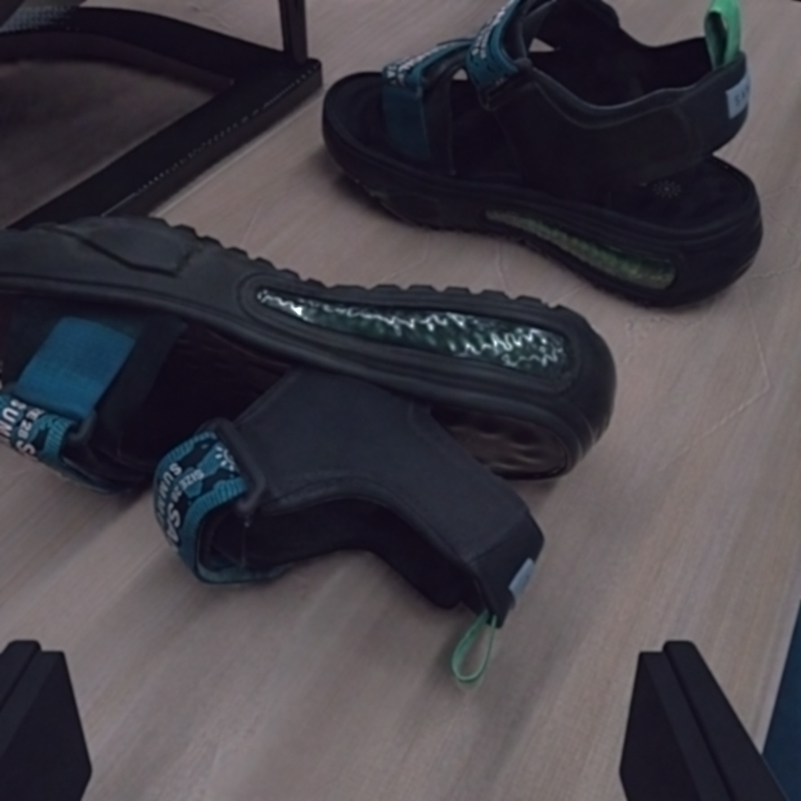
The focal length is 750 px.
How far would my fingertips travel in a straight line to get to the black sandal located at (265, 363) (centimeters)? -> 12.1 centimeters
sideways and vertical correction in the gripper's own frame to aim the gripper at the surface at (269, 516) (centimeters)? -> Left by 3.1 centimeters / down by 4.2 centimeters
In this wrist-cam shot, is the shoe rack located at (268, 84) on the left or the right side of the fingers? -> Left
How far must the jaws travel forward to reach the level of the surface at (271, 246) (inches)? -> 9.5 inches
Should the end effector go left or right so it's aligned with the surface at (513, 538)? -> Right
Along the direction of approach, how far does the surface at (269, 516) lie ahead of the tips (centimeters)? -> 11.0 centimeters
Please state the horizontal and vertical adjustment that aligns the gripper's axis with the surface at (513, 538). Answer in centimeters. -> Right by 3.2 centimeters / down by 2.3 centimeters
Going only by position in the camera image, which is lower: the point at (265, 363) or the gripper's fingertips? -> The gripper's fingertips
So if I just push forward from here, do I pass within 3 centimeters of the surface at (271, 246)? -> No
